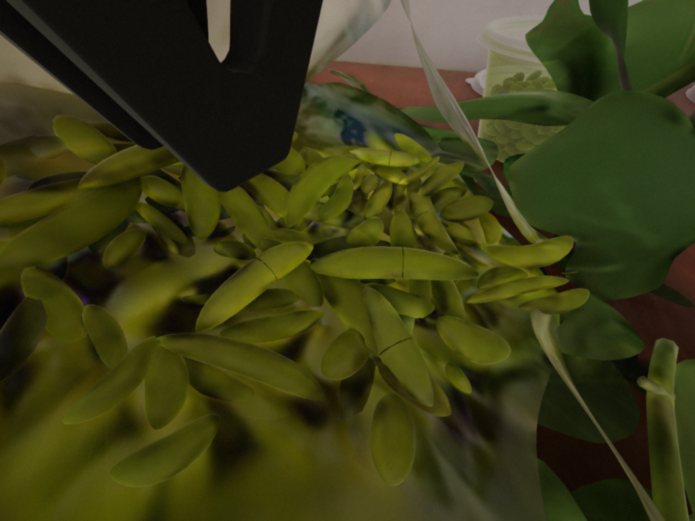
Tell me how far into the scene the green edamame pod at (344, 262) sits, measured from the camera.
About 8.3 centimeters.
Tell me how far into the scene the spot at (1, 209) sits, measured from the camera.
About 5.9 centimeters.
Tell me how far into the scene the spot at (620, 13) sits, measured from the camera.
About 10.0 centimeters.
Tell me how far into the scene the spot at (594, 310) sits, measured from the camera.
About 9.3 centimeters.
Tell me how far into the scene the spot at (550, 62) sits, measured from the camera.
About 12.2 centimeters.
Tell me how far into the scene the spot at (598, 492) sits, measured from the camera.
About 7.8 centimeters.
